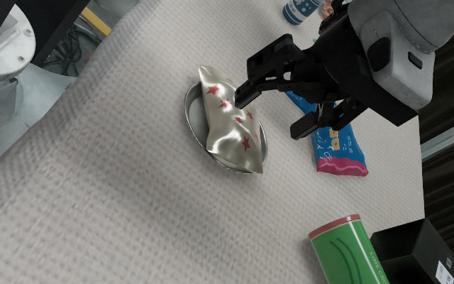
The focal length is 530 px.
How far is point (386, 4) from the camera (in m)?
0.48
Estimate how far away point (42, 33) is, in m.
1.21
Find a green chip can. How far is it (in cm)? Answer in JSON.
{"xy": [341, 251], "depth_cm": 64.5}
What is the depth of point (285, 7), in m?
1.00
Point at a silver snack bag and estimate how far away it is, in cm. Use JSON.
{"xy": [234, 142], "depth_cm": 63.3}
